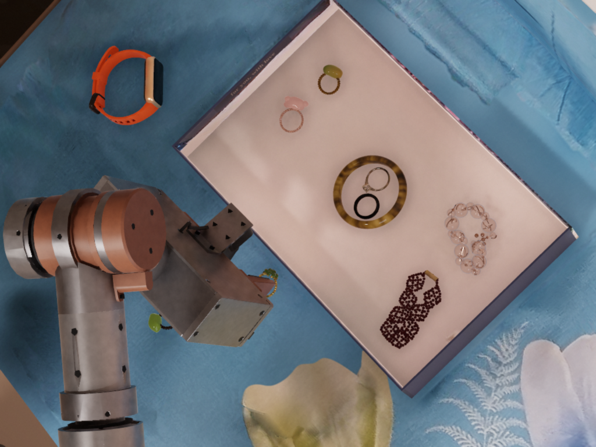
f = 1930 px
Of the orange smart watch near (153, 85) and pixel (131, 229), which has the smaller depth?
pixel (131, 229)
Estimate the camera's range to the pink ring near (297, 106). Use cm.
166
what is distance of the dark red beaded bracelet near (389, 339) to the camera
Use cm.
158
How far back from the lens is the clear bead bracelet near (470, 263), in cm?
157
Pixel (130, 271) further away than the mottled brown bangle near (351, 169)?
Nope.
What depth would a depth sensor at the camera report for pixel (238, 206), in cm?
166
